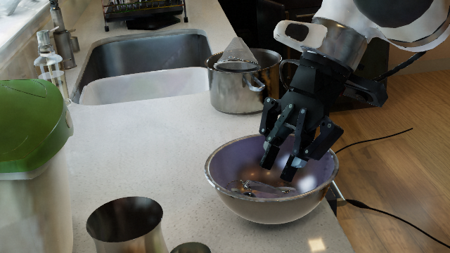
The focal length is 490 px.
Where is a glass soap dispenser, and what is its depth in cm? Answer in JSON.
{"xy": [49, 67], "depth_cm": 112.8}
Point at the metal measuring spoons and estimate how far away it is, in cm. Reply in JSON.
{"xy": [289, 191], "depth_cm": 73.8}
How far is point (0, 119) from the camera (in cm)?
56.2
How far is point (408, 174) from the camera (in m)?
2.469
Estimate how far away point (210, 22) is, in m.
1.872
